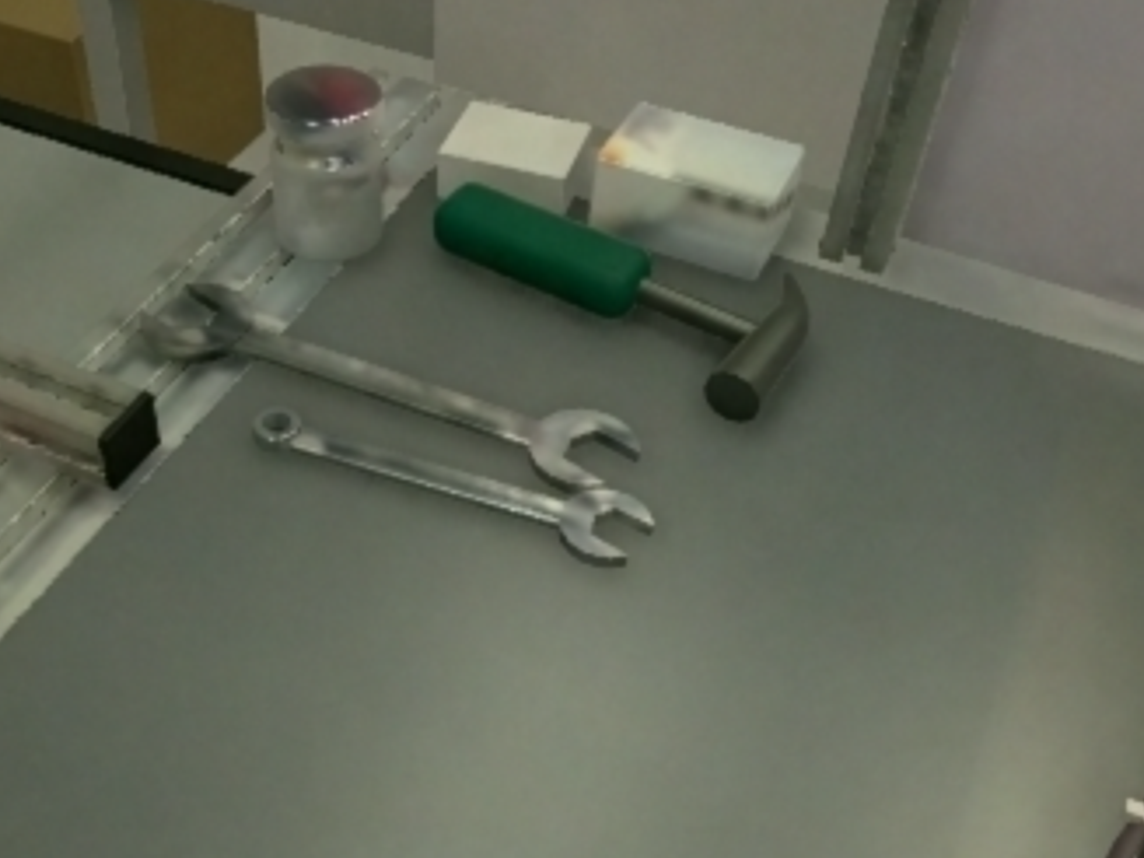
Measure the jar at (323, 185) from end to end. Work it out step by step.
True size ≈ 8.2 cm
Edges: (323, 63), (323, 261)
Size in the image = 261 - 63 = 198 px
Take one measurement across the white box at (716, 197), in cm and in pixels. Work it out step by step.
True size ≈ 9.0 cm
Edges: (595, 164), (790, 217)
Size in the image = √((790 - 595)² + (217 - 164)²) = 202 px
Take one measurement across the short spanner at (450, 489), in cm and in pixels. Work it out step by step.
True size ≈ 13.1 cm
Edges: (256, 440), (594, 526)
Size in the image = √((594 - 256)² + (526 - 440)²) = 349 px
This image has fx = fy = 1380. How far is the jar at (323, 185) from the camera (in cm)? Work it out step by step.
Depth = focal length × true size / size in the image = 1380 × 8.2 / 198 = 57.2 cm
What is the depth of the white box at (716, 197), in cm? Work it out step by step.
Depth = focal length × true size / size in the image = 1380 × 9.0 / 202 = 61.5 cm
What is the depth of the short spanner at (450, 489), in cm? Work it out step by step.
Depth = focal length × true size / size in the image = 1380 × 13.1 / 349 = 51.8 cm
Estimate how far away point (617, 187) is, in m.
0.603
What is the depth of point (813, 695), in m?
0.455
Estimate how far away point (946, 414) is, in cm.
55.1
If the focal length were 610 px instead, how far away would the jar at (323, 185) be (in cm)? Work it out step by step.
Depth = focal length × true size / size in the image = 610 × 8.2 / 198 = 25.3 cm
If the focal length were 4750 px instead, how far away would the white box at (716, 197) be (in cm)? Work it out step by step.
Depth = focal length × true size / size in the image = 4750 × 9.0 / 202 = 211.6 cm
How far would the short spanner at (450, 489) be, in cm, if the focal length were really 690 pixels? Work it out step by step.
Depth = focal length × true size / size in the image = 690 × 13.1 / 349 = 25.9 cm
